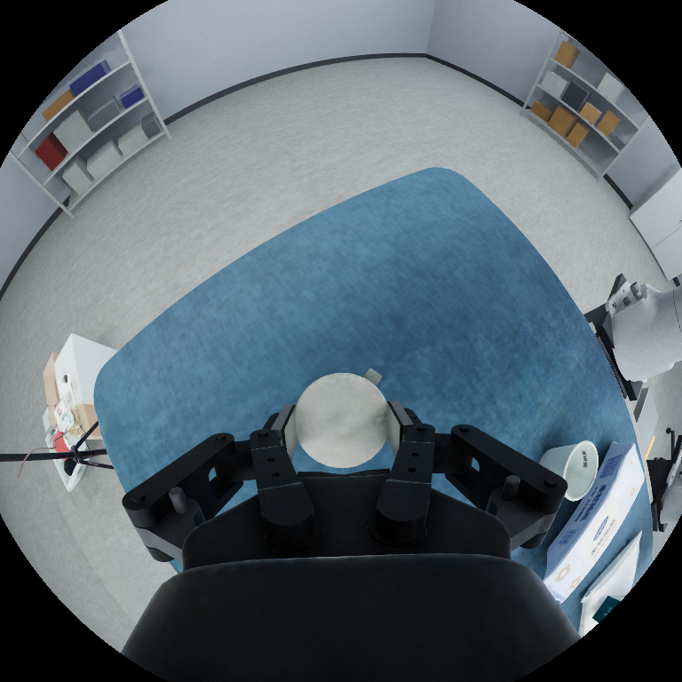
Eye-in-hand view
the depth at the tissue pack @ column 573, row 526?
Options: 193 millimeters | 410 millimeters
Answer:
193 millimeters
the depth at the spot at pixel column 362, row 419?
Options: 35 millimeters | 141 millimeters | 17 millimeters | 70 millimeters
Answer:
141 millimeters
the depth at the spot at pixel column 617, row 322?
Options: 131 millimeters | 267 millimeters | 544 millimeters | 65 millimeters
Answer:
267 millimeters
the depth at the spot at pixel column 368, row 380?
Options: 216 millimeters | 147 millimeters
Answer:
147 millimeters
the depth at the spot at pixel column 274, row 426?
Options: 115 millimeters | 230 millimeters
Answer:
115 millimeters
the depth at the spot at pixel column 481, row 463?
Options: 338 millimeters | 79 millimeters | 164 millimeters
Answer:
79 millimeters
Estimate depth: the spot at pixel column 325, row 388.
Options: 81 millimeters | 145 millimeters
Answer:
145 millimeters
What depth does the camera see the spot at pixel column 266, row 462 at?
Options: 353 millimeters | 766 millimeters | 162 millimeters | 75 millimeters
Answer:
75 millimeters
